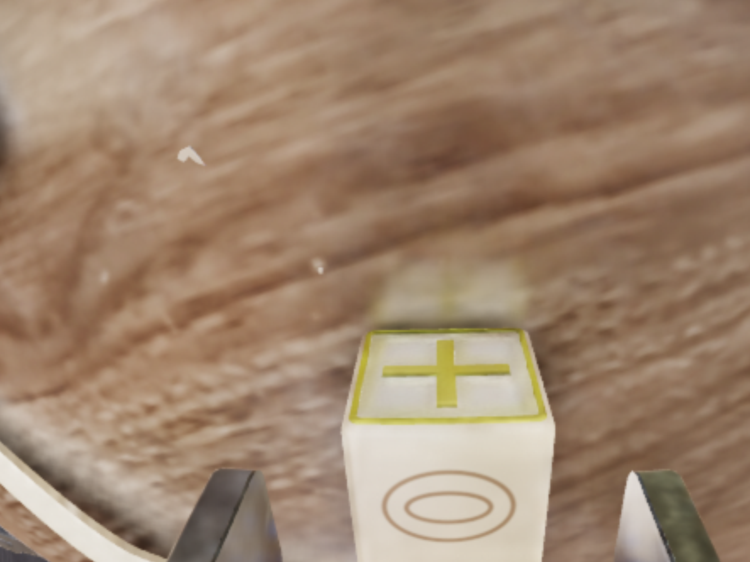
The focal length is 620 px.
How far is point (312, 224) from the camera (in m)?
0.103
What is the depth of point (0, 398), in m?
0.115
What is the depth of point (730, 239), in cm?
10.3
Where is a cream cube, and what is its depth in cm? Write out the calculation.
Position in the image: (410, 476)
Edges: (344, 453), (553, 453)
Size in pixels = 553 - 344 = 209 px
Actual size: about 2.9 cm
Distance from the camera = focal length * actual size / size in pixels = 620 * 2.9 / 209 = 8.6 cm
